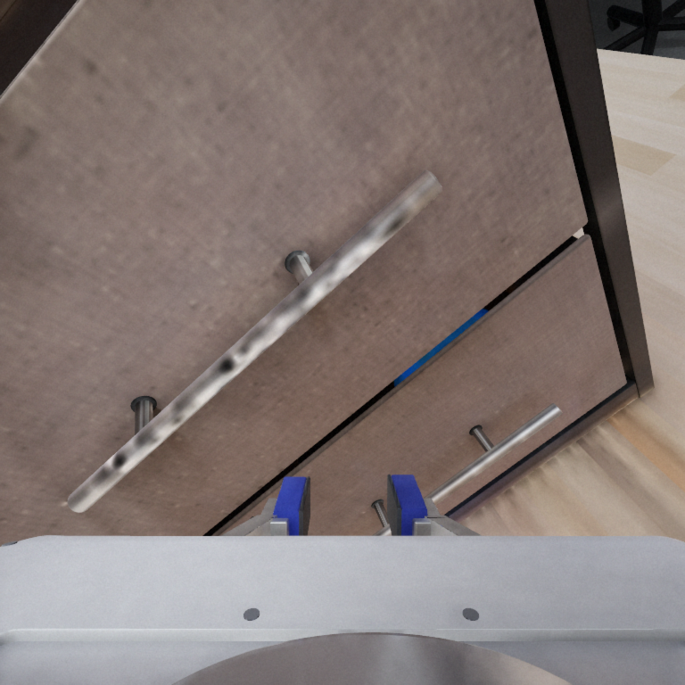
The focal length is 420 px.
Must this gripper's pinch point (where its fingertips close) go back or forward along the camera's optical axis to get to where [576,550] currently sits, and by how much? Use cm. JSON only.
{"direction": "back", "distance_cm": 7.6}

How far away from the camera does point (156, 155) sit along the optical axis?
13.2 centimetres

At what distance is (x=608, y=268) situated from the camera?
251mm

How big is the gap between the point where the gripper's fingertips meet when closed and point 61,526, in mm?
157

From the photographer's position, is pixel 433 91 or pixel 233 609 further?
pixel 433 91

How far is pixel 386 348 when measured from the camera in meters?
0.23

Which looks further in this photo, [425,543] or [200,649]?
[425,543]

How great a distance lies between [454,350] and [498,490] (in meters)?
0.22

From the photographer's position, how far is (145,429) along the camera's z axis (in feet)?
0.56

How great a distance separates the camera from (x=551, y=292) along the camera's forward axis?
0.24m

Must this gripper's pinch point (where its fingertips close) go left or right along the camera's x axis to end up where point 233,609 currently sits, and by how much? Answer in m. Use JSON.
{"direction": "left", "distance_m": 0.026}

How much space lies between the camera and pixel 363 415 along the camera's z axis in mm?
255

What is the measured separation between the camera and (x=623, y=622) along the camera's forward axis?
3.40 inches

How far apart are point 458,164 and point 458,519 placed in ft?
1.15

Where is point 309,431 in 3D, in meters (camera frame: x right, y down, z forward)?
(-0.020, 0.052, 0.247)

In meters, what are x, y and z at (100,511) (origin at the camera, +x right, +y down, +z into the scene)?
(-0.130, 0.091, 0.225)

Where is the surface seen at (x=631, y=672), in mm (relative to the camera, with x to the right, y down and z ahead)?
(53, 61, 77)

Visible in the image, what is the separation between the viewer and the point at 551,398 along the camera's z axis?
326 millimetres

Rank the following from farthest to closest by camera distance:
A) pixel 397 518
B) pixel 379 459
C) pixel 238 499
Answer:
pixel 379 459 → pixel 238 499 → pixel 397 518

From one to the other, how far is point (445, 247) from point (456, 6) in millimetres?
90

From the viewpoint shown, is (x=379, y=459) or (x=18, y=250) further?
(x=379, y=459)

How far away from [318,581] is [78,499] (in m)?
0.13

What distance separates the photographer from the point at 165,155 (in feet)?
0.44

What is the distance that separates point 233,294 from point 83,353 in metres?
0.06

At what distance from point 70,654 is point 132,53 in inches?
5.65

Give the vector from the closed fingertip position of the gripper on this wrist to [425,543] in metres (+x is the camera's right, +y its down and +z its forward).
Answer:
(0.020, -0.013, -0.073)

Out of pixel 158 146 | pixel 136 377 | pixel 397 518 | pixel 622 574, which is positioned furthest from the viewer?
pixel 136 377
